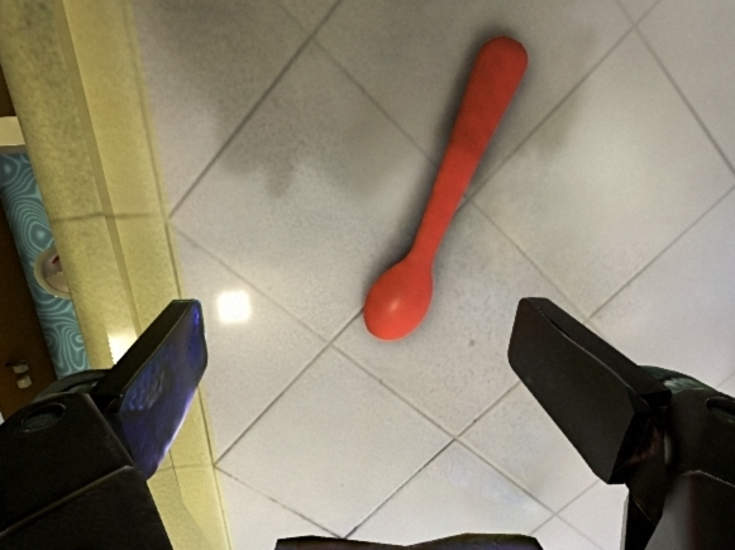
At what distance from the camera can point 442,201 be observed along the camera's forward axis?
17.2cm

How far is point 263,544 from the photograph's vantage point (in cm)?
23.7

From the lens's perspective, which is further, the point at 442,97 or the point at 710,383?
the point at 710,383

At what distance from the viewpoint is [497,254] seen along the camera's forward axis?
0.651ft

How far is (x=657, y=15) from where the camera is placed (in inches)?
6.85

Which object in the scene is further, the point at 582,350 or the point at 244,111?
the point at 244,111

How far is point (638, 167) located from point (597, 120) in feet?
0.118

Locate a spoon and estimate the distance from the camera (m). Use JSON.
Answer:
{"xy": [402, 291], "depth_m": 0.182}

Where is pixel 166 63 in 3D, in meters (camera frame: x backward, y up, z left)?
(-0.136, 0.092, 0.089)

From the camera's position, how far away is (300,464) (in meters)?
0.221

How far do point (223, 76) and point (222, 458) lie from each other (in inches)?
8.39

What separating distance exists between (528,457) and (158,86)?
12.01 inches

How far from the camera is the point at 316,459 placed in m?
0.222

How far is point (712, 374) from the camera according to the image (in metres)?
0.256

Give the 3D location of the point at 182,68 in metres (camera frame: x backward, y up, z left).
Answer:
(-0.138, 0.091, 0.082)

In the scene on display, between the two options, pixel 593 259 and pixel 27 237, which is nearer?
pixel 593 259

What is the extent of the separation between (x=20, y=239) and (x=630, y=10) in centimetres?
50.7

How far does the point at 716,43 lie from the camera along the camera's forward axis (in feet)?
0.604
